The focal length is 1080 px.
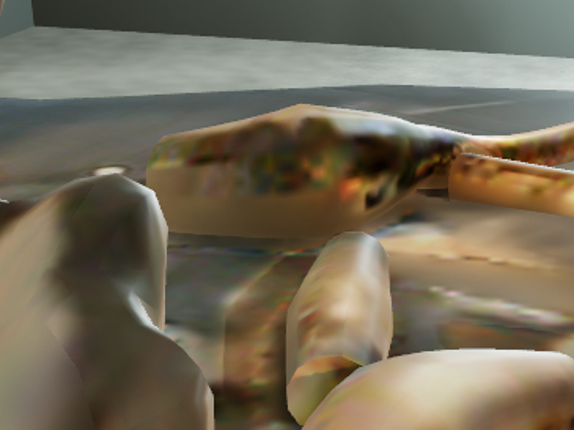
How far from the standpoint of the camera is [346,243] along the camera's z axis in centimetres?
15.6

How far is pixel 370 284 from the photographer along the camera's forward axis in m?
0.14

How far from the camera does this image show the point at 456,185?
7.50 inches

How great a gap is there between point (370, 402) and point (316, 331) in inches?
1.02

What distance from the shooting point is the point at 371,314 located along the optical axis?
133 millimetres

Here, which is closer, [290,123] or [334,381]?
[334,381]

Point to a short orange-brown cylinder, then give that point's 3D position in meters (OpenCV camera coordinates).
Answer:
(562,197), at (0.046, -0.003, 0.181)

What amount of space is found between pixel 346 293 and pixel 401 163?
53 millimetres

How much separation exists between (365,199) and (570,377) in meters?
0.07

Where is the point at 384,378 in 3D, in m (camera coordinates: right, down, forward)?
(0.010, 0.016, 0.105)

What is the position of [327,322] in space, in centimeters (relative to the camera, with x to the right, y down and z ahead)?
(0.5, 1.3, 12.9)

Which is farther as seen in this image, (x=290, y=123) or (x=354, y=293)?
(x=290, y=123)

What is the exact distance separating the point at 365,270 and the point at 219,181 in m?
0.04

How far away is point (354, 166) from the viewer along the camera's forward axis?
0.18m

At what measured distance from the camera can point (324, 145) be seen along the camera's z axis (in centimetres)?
17.5

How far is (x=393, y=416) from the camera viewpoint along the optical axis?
0.328 ft

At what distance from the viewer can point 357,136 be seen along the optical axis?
0.18 metres
